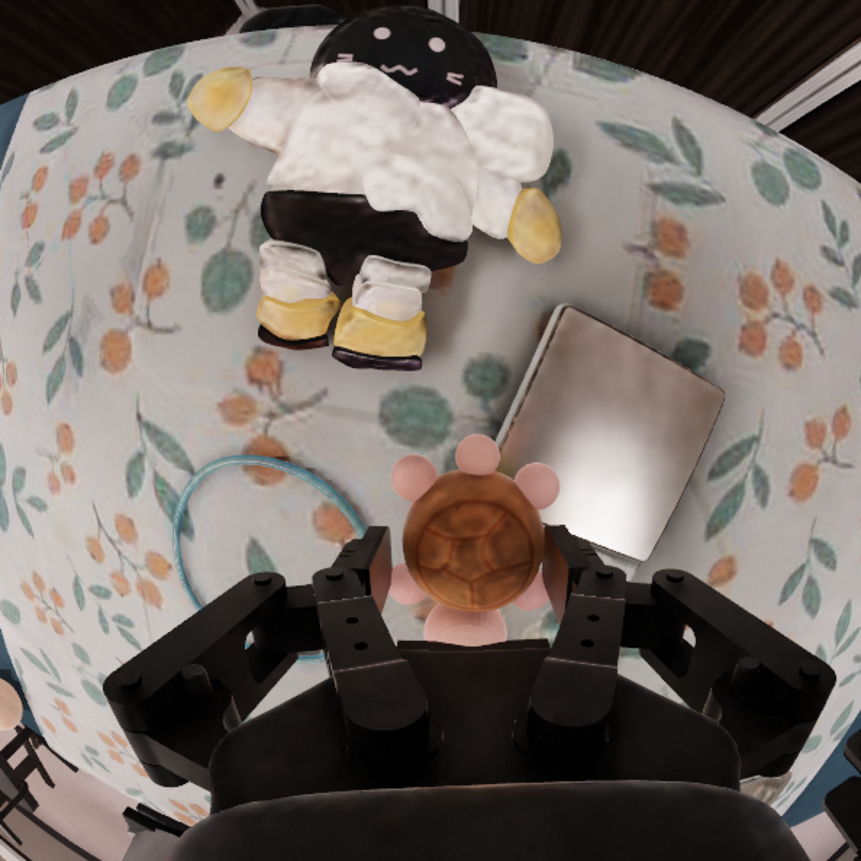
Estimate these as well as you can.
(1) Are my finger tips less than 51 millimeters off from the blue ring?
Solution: no
